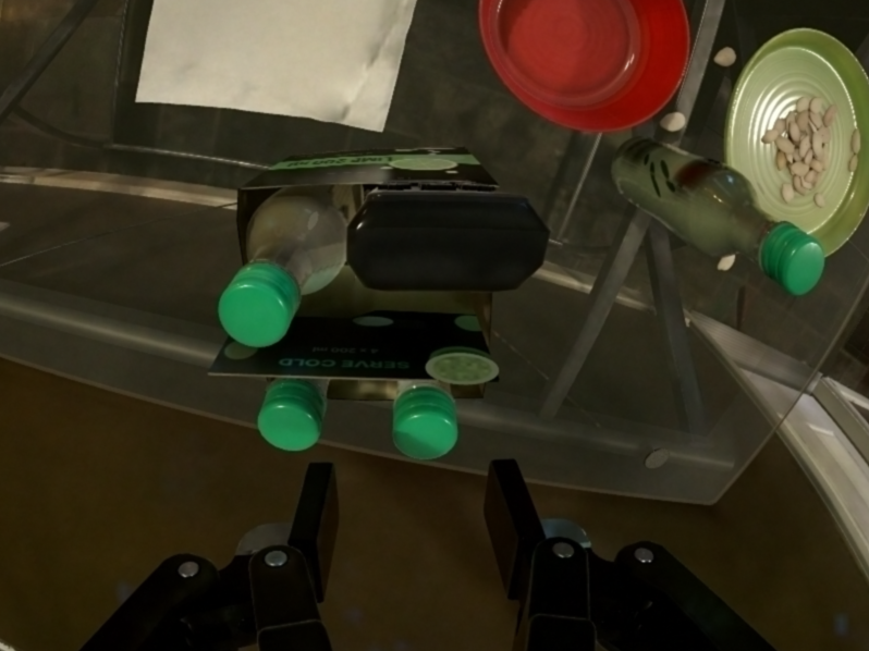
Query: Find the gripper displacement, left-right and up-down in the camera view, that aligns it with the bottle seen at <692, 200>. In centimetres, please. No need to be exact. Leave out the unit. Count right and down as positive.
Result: 14, -9
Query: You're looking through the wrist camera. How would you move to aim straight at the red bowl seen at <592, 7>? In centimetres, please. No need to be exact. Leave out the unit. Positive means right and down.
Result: 12, -21
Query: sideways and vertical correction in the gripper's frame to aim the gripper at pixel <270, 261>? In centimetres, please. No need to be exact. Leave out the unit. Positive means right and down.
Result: -5, -6
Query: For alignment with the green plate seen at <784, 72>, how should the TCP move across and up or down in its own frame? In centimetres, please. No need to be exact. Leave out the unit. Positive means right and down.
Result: 28, -21
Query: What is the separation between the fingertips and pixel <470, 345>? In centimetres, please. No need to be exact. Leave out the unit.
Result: 7
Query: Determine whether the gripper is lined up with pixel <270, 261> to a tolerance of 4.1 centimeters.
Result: no
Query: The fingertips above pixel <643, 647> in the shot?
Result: yes
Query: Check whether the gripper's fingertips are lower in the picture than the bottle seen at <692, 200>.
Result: yes
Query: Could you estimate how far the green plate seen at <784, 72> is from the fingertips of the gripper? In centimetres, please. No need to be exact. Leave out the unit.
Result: 37
